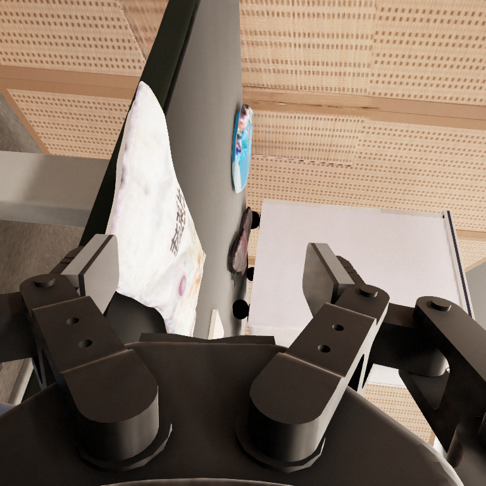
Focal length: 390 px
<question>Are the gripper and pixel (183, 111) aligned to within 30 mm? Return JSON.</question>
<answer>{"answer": false}</answer>
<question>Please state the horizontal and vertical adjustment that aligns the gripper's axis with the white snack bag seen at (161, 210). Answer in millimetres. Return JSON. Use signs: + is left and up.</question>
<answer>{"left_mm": 30, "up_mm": 1}</answer>
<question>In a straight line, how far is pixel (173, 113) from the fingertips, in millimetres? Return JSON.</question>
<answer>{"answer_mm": 196}</answer>
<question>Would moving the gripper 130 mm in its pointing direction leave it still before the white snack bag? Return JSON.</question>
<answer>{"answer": false}</answer>
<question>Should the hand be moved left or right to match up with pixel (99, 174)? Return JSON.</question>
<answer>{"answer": "left"}</answer>
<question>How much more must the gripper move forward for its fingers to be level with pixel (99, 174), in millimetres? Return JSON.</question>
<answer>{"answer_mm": 351}</answer>
